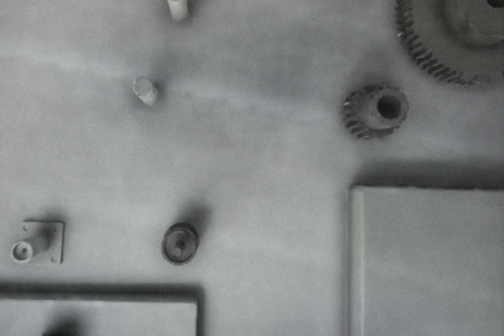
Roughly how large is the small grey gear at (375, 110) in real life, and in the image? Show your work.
Real span ≈ 2.7 cm
Edge pixels: (346, 126), (405, 96)
Apparent span = √((405 - 346)² + (126 - 96)²) = 66 px
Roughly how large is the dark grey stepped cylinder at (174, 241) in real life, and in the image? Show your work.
Real span ≈ 1.3 cm
Edge pixels: (163, 238), (196, 249)
Apparent span = √((196 - 163)² + (249 - 238)²) = 35 px
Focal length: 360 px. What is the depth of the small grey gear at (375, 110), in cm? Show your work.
Distance = focal length · real span / apparent span = 360 · 2.7 / 66 = 14.7 cm
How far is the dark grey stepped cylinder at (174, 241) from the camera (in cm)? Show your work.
Distance = focal length · real span / apparent span = 360 · 1.3 / 35 = 13.4 cm
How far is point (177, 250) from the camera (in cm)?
12.9
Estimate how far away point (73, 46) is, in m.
0.156
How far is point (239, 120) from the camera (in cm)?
15.6
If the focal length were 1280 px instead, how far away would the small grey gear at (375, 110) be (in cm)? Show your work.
Distance = focal length · real span / apparent span = 1280 · 2.7 / 66 = 52.4 cm
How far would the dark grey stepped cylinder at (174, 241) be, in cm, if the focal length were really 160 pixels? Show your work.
Distance = focal length · real span / apparent span = 160 · 1.3 / 35 = 5.9 cm
